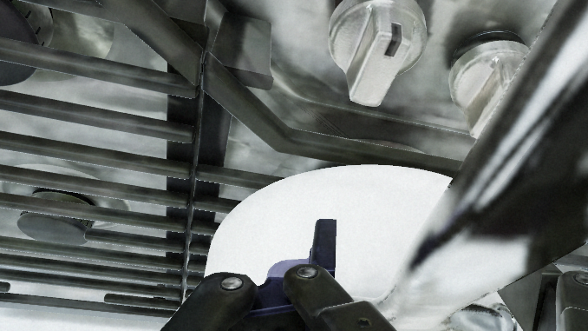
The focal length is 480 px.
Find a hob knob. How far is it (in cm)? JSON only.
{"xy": [376, 43], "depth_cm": 18.4}
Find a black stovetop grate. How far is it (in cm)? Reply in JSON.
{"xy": [235, 64], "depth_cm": 21.3}
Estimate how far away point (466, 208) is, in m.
0.068
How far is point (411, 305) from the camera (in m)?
0.129
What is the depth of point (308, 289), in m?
0.112
